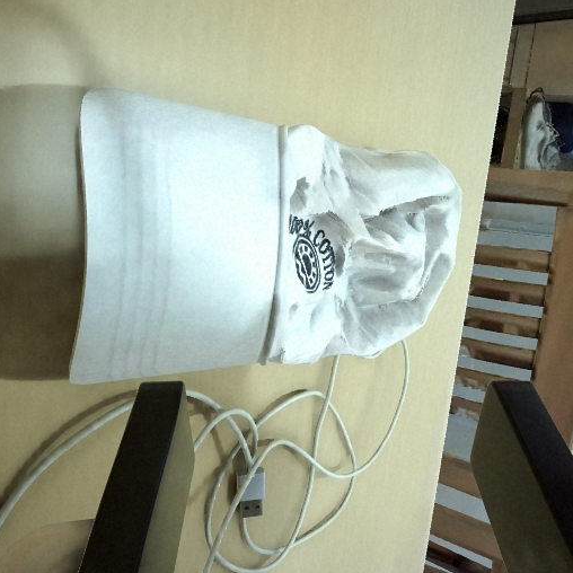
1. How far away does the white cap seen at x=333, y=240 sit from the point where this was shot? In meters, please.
I'd estimate 0.258 meters.
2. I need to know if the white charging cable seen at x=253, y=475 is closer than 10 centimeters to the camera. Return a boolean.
False
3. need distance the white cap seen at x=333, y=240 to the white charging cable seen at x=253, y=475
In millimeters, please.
137 millimeters or so.
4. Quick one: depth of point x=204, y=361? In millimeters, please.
Close to 206 millimeters.
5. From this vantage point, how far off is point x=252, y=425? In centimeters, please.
Around 29.2 centimeters.
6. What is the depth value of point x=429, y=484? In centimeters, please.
Looks like 59.7 centimeters.
